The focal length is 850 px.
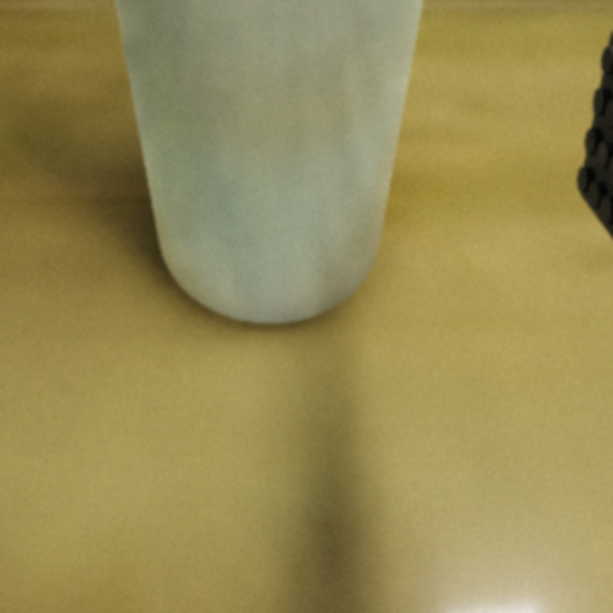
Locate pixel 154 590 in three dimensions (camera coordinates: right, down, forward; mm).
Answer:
(-26, 48, 154)

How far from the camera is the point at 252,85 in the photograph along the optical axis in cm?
11.9

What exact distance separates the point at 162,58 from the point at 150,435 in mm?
78

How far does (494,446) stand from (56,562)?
0.084m

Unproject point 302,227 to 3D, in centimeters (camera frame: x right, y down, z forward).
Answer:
(-0.1, -1.4, 15.1)

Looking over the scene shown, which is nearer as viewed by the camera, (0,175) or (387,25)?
(387,25)

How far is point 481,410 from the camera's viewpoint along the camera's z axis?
0.175 m

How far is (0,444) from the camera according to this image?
0.165 meters

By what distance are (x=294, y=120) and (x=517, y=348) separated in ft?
0.267

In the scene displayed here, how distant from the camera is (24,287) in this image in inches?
7.21

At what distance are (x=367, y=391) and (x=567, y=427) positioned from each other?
3.9 centimetres

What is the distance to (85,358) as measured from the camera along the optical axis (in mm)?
176

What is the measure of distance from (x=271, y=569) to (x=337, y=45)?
93 mm

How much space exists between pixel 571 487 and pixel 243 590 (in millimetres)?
64

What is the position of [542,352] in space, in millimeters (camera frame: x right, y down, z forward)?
(49, 9, 182)

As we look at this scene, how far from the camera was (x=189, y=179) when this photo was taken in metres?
0.143

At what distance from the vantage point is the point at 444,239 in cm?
19.6

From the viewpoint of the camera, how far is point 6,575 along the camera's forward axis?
154 millimetres

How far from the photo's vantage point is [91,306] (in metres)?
0.182
